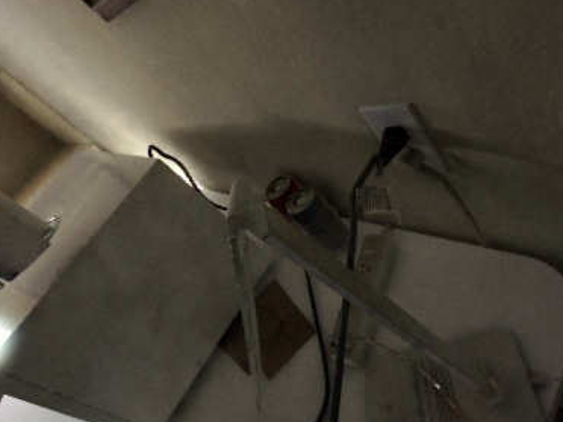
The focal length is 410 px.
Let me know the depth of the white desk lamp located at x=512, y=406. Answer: approximately 422 mm
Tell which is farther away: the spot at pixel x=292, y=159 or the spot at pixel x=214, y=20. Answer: the spot at pixel x=292, y=159
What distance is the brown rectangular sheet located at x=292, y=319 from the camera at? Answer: approximately 689 mm
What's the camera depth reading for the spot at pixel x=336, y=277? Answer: approximately 288 mm
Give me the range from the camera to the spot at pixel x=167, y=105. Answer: approximately 816 mm
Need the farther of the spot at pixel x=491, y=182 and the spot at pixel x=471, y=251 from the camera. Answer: the spot at pixel x=471, y=251
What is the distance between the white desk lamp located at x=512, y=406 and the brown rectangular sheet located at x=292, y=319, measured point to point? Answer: approximately 347 mm
